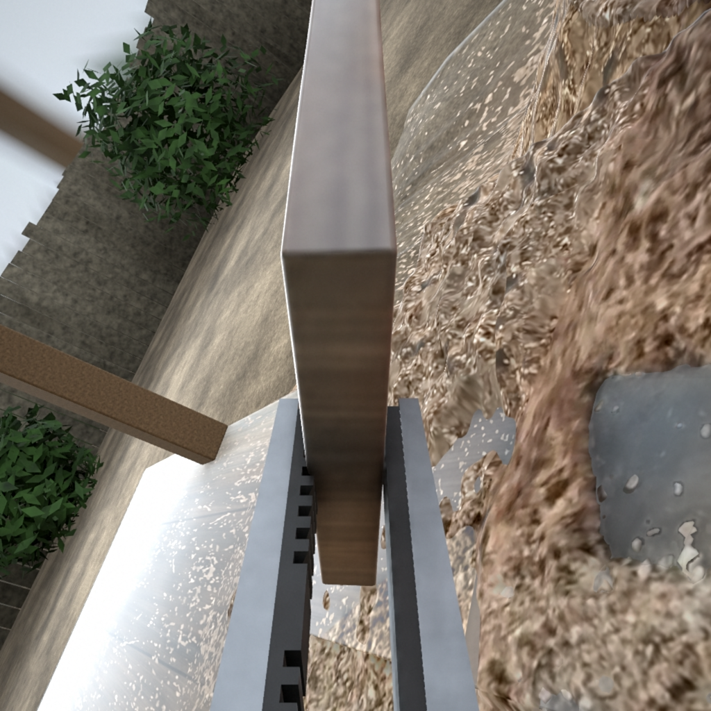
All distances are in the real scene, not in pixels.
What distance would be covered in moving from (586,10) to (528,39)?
833 mm

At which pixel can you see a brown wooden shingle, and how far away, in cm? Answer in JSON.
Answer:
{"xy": [340, 231], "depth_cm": 6.4}

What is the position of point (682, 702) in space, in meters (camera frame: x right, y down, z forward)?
(0.126, 0.134, 0.230)

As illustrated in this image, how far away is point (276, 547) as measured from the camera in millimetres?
83

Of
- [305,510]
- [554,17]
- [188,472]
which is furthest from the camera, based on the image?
[188,472]

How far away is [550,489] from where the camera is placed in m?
0.329

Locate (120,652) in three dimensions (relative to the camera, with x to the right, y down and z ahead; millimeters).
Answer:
(-398, 503, 1006)

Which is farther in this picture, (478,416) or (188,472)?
(188,472)

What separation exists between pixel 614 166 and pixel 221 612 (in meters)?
0.636

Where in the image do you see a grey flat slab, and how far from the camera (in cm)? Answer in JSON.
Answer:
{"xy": [650, 399], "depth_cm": 31.0}

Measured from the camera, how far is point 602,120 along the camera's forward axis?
42.9 centimetres

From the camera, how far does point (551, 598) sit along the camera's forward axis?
11.60 inches

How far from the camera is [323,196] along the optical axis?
69 millimetres

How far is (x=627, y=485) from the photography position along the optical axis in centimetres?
29.7

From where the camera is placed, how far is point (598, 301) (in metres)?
0.358

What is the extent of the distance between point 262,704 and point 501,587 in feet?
0.982

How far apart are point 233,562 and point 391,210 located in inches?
29.99

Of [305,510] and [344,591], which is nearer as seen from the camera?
[305,510]

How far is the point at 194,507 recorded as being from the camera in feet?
3.379
